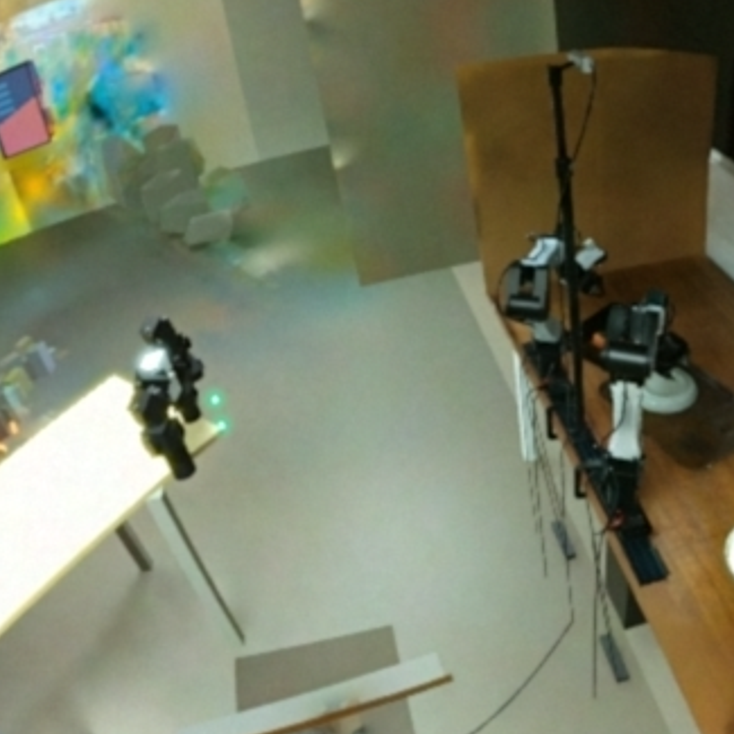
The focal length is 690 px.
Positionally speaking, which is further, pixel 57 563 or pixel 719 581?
pixel 57 563

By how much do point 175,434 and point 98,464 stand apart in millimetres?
424

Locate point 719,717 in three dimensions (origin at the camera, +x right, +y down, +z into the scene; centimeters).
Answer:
(58.8, 59.9, 96.7)

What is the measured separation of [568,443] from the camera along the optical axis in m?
1.61

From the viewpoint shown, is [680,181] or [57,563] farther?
[680,181]

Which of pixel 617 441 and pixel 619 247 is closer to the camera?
pixel 617 441

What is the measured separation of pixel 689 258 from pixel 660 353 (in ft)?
3.25

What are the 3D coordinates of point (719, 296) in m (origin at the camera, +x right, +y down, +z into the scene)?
(1.112, -0.240, 2.005)

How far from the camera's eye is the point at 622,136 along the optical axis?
2.00m

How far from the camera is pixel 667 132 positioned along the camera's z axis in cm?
199.4

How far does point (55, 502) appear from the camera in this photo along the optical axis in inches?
73.65

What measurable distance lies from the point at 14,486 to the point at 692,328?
2.13m

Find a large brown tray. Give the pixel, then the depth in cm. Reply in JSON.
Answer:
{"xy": [692, 437], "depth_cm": 153.1}

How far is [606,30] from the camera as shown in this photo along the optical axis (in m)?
2.70

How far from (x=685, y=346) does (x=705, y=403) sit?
0.26m

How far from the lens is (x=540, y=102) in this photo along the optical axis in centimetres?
192.2

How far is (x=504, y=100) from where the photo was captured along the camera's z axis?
1912 millimetres

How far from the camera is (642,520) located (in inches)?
51.22
